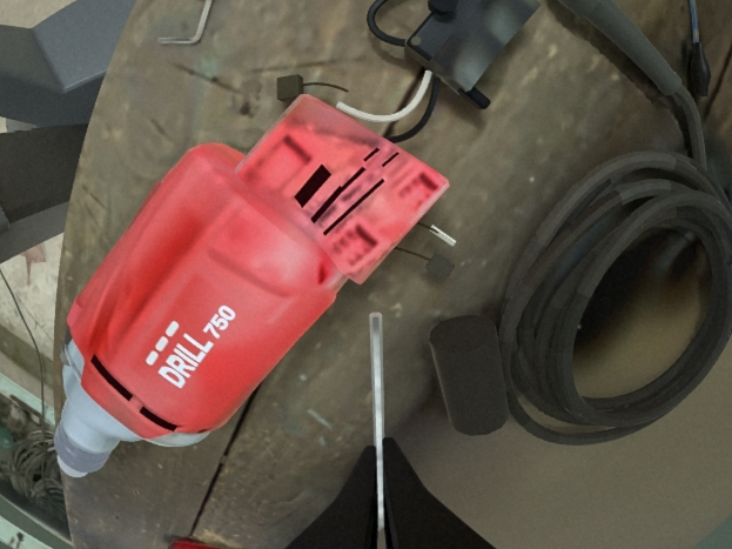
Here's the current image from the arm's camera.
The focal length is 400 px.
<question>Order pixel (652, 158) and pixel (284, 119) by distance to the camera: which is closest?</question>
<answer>pixel (284, 119)</answer>
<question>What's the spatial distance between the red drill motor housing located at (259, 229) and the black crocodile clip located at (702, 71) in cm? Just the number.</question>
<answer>22.7</answer>
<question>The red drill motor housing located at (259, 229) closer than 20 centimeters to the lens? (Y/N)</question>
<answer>Y</answer>
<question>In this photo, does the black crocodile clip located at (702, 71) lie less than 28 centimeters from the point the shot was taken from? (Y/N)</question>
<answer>Y</answer>
